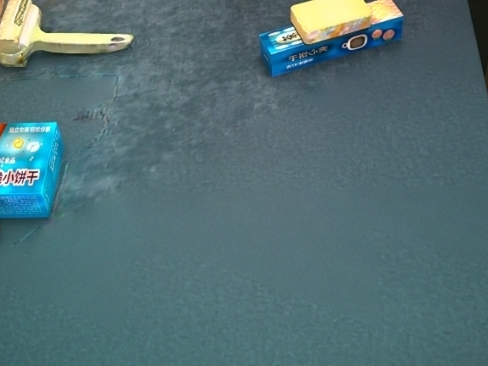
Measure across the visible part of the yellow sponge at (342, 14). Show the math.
Real span ~ 11.9 cm
Endpoints: (294, 27), (369, 7)
Span in the image = sqrt((369 - 294)**2 + (27 - 7)**2) = 78 px
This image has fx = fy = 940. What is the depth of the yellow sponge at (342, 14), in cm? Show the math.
Distance = focal length * real span / span in the image = 940 * 11.9 / 78 = 143.4 cm
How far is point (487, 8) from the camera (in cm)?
201.4
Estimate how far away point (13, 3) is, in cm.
153.6
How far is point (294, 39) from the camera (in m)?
1.451
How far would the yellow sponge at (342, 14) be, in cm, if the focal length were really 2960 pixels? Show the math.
Distance = focal length * real span / span in the image = 2960 * 11.9 / 78 = 451.6 cm
